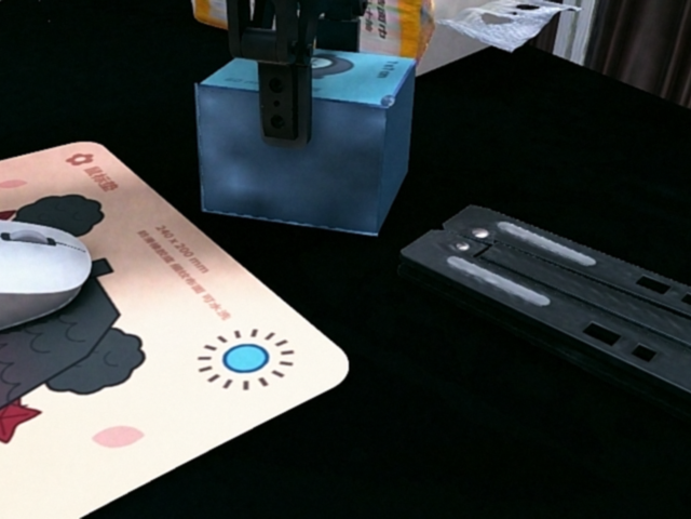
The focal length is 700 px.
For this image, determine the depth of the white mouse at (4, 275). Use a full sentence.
Relative to the camera, the white mouse at (4, 275) sits at a depth of 26.0 cm.

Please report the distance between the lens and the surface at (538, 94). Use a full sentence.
The surface at (538, 94) has a depth from the camera of 50.6 cm.

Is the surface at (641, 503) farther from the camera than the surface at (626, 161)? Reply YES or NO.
NO

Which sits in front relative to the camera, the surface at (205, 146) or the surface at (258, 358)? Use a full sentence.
Measured from the camera, the closer of the surface at (205, 146) and the surface at (258, 358) is the surface at (258, 358).

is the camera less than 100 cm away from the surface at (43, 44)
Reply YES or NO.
YES

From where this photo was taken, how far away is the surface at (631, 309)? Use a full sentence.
In camera coordinates, the surface at (631, 309) has a depth of 26.9 cm.

